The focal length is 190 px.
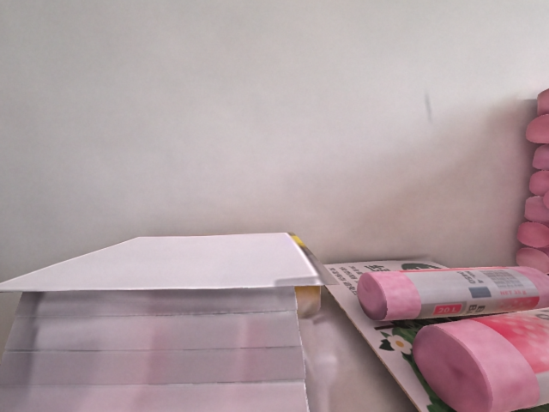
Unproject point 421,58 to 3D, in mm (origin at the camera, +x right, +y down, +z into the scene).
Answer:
(145, -145, 187)

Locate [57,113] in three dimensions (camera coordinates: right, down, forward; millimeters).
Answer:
(-187, -80, 165)

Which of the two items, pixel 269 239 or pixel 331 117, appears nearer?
pixel 269 239

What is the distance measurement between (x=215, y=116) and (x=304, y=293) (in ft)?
0.559

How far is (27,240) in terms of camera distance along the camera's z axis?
173mm

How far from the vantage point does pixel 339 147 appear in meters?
0.189

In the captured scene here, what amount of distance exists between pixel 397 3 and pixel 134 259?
301mm

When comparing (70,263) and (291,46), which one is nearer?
(70,263)

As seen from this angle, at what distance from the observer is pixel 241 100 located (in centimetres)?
17.7

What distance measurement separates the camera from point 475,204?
0.682ft

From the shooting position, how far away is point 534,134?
0.634 ft

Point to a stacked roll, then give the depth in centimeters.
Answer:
(530, 237), 20.4 centimeters

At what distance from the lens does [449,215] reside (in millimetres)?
207

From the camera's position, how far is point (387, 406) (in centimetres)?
8.4

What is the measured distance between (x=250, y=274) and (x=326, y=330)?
0.282 ft

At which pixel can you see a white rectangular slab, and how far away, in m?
(237,260), 0.096 m

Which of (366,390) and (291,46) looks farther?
(291,46)

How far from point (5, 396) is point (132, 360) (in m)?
0.044

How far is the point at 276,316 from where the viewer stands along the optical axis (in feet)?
0.233
